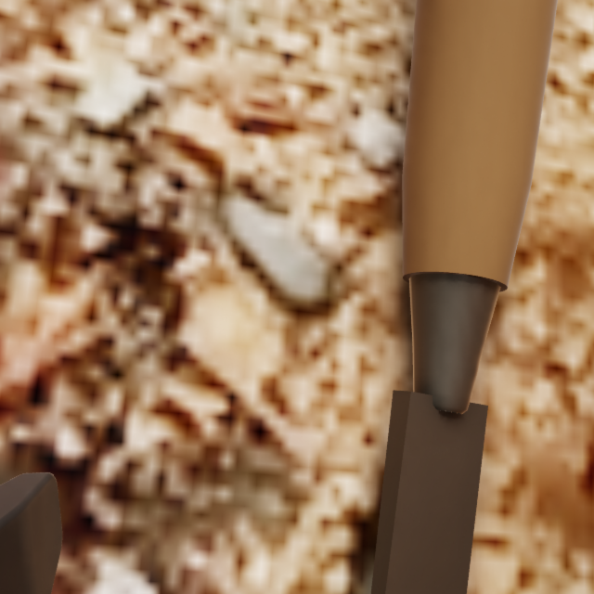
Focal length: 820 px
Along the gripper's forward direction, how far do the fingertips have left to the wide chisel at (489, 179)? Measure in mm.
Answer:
That'd be 85mm.
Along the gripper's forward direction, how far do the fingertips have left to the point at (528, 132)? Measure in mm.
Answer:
That'd be 92mm.
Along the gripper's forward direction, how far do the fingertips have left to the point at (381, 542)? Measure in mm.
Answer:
That'd be 62mm.
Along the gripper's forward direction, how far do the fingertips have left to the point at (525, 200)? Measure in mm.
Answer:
That'd be 90mm.
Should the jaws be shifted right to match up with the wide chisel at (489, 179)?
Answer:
yep
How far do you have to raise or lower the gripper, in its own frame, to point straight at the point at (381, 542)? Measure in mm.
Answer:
Shift 43mm down.
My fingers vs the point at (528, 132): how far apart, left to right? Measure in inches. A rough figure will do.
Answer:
Maybe 2in to the right.
